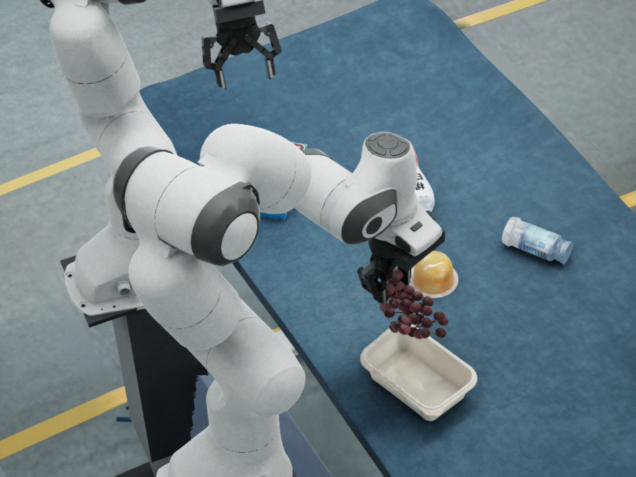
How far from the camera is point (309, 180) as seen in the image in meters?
2.174

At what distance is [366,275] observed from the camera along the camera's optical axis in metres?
2.513

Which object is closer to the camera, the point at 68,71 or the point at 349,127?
the point at 68,71

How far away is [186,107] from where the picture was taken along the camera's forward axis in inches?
124.88

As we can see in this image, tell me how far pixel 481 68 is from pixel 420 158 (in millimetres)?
300

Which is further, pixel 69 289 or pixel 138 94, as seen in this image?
pixel 69 289

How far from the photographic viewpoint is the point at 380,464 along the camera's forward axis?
2581mm

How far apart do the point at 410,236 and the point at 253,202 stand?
477mm

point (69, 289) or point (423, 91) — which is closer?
point (69, 289)

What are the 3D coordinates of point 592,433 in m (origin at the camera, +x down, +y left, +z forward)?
(0.327, -0.459, 2.593)

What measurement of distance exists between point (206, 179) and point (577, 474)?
0.901 meters

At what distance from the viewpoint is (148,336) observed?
9.470 ft

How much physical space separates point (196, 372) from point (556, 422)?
0.760m

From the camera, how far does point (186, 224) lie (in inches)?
78.49

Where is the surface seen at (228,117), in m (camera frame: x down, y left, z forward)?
(-0.247, 0.182, 3.150)

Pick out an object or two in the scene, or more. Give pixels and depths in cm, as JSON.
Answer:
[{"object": "clear water bottle", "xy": [531, 236], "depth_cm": 283.7}, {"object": "cream plastic tray", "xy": [400, 359], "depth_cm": 270.9}, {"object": "dark red grapes", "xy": [404, 296], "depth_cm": 261.7}]

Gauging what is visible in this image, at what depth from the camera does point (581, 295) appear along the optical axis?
2801mm

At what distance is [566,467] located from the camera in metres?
2.549
